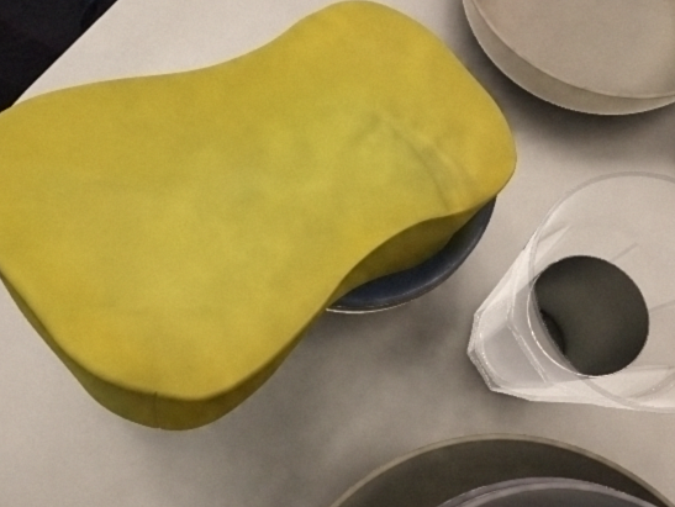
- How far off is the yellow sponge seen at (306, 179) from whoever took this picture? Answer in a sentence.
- Measured from the camera, the yellow sponge seen at (306, 179) is 8 inches away.
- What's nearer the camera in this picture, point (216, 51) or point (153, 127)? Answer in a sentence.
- When point (216, 51) and point (153, 127) are compared by distance to the camera, the closer is point (153, 127).
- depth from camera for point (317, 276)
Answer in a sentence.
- The camera depth at point (317, 276) is 7 inches.
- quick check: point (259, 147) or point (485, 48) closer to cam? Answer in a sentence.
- Of point (485, 48) and point (259, 147), the one nearer the lens is point (259, 147).
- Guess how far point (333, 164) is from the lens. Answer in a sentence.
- The distance from the camera to point (333, 164) is 8 inches.
